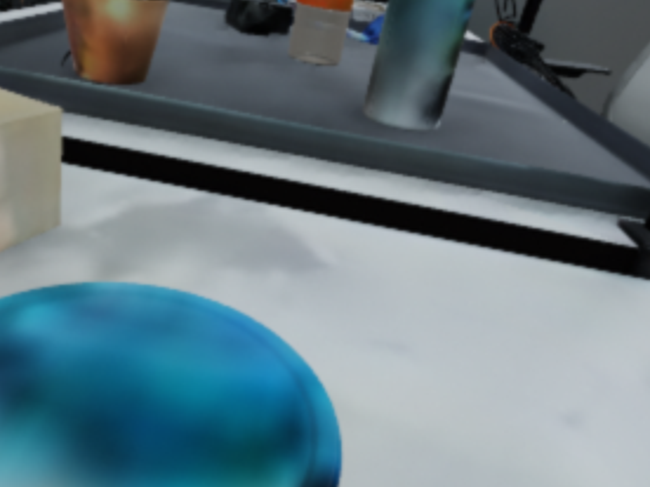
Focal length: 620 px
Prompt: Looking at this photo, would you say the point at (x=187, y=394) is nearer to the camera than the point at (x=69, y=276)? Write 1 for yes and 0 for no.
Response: 1

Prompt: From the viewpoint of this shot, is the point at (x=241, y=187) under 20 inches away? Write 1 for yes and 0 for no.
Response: 1

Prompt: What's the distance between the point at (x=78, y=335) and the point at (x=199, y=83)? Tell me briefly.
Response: Approximately 20 inches.

